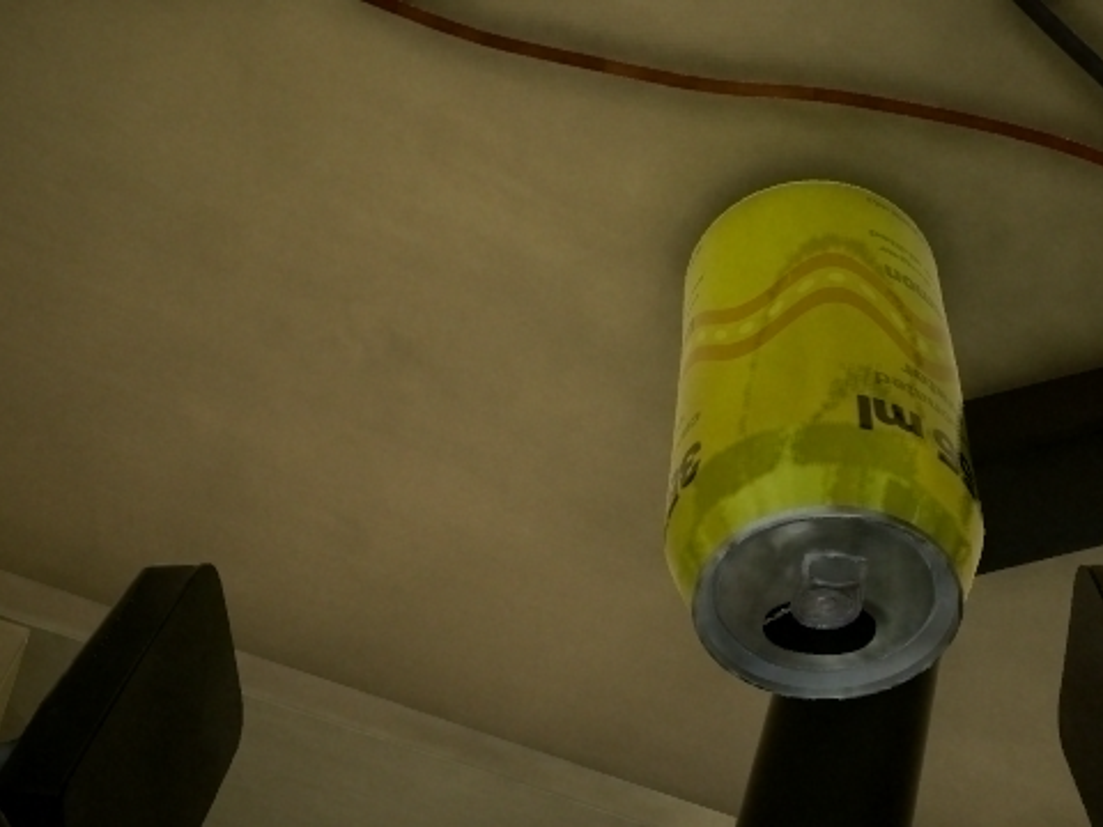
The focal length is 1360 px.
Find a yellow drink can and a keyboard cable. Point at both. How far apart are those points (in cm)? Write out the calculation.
Yellow drink can: at (784, 304), depth ≈ 29.7 cm
Keyboard cable: at (1037, 14), depth ≈ 31.1 cm
Gap in the image plane ≈ 8.9 cm
Depth gap = 31.1 - 29.7 = 1.4 cm
Straight-line distance = √(gap in the image plane² + depth gap²) = √(8.9² + 1.4²) = 9.0 cm
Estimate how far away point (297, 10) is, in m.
0.325
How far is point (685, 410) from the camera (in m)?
0.296
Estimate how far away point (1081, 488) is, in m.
0.375
